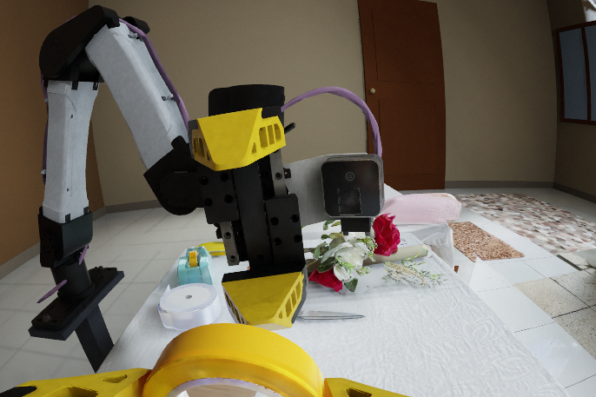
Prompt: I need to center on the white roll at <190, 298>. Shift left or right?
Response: left

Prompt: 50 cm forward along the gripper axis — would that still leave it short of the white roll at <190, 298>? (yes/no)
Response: no

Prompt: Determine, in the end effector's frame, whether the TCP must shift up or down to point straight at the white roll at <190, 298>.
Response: down

